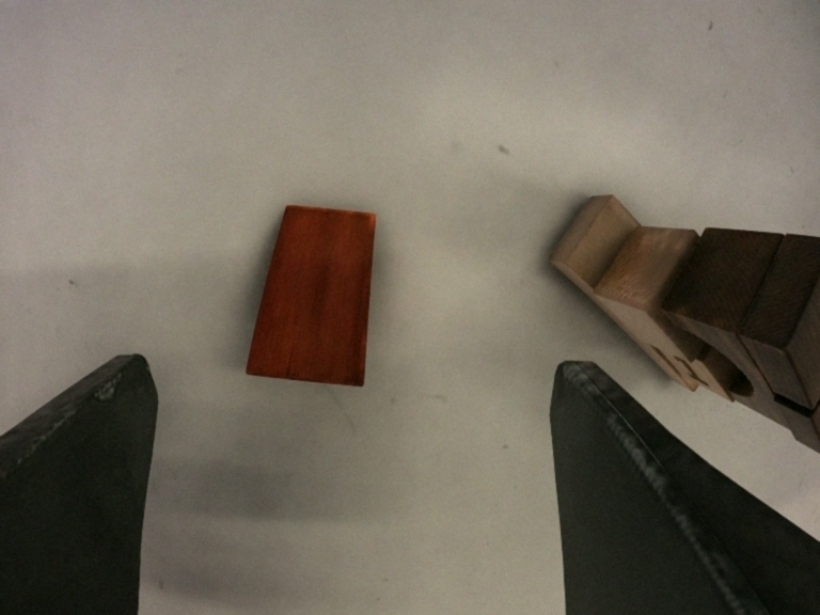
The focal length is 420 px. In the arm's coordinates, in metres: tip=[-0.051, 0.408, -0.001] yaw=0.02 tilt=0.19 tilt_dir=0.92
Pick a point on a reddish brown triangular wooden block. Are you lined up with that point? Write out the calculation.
Reddish brown triangular wooden block: pixel (320, 330)
Where the gripper would land: (348, 377)
Error right in the picture ~ -0.007 m
Error up in the picture ~ 0.010 m
Picture right, in the arm's axes = (cos(yaw), sin(yaw)) = (cos(0.02), sin(0.02)) = (1.000, 0.020)
Picture up, in the arm's axes = (-sin(yaw), cos(yaw)) = (-0.020, 1.000)
Move = error right * picture right + error up * picture up = -0.007 * (1.000, 0.020) + 0.010 * (-0.020, 1.000) = (-0.007, 0.010) m
Target = tip + move = (-0.051, 0.408) + (-0.007, 0.010) = (-0.058, 0.418) m
Distance to move = sqrt((-0.007)**2 + 0.010**2) = 0.012 m
Lined up (within 0.02 m)? 0.012 < 0.02, so yes
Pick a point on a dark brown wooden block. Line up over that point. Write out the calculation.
Dark brown wooden block: pixel (706, 282)
Where the gripper would land: (348, 377)
Error right in the picture ~ 0.092 m
Error up in the picture ~ 0.025 m
Picture right, in the arm's axes = (cos(yaw), sin(yaw)) = (cos(0.02), sin(0.02)) = (1.000, 0.020)
Picture up, in the arm's axes = (-sin(yaw), cos(yaw)) = (-0.020, 1.000)
Move = error right * picture right + error up * picture up = 0.092 * (1.000, 0.020) + 0.025 * (-0.020, 1.000) = (0.091, 0.027) m
Target = tip + move = (-0.051, 0.408) + (0.091, 0.027) = (0.040, 0.435) m
Distance to move = sqrt(0.091**2 + 0.027**2) = 0.095 m
Lined up already (within 0.02 m)? 0.095 >= 0.02, so no
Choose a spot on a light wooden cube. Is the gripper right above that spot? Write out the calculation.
Light wooden cube: pixel (644, 290)
Where the gripper would land: (348, 377)
Error right in the picture ~ 0.083 m
Error up in the picture ~ 0.019 m
Picture right, in the arm's axes = (cos(yaw), sin(yaw)) = (cos(0.02), sin(0.02)) = (1.000, 0.020)
Picture up, in the arm's axes = (-sin(yaw), cos(yaw)) = (-0.020, 1.000)
Move = error right * picture right + error up * picture up = 0.083 * (1.000, 0.020) + 0.019 * (-0.020, 1.000) = (0.083, 0.021) m
Target = tip + move = (-0.051, 0.408) + (0.083, 0.021) = (0.032, 0.429) m
Distance to move = sqrt(0.083**2 + 0.021**2) = 0.086 m
Lined up (within 0.02 m)? 0.086 >= 0.02, so no
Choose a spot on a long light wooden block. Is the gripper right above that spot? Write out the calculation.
Long light wooden block: pixel (612, 218)
Where the gripper would land: (348, 377)
Error right in the picture ~ 0.088 m
Error up in the picture ~ 0.040 m
Picture right, in the arm's axes = (cos(yaw), sin(yaw)) = (cos(0.02), sin(0.02)) = (1.000, 0.020)
Picture up, in the arm's axes = (-sin(yaw), cos(yaw)) = (-0.020, 1.000)
Move = error right * picture right + error up * picture up = 0.088 * (1.000, 0.020) + 0.040 * (-0.020, 1.000) = (0.087, 0.042) m
Target = tip + move = (-0.051, 0.408) + (0.087, 0.042) = (0.036, 0.450) m
Distance to move = sqrt(0.087**2 + 0.042**2) = 0.097 m
Lined up (within 0.02 m)? 0.097 >= 0.02, so no
